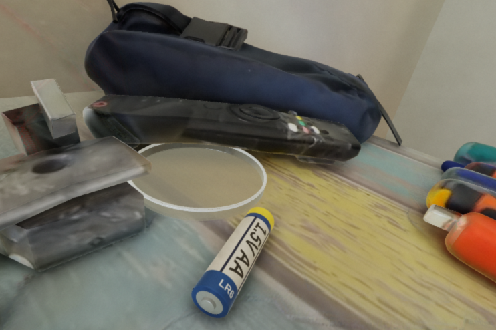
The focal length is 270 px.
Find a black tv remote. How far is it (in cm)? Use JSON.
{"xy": [186, 120], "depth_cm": 16.1}
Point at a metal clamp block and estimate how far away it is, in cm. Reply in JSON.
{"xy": [73, 194], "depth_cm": 8.9}
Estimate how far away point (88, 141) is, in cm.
11.8
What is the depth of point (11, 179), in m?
0.088
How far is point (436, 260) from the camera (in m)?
0.136
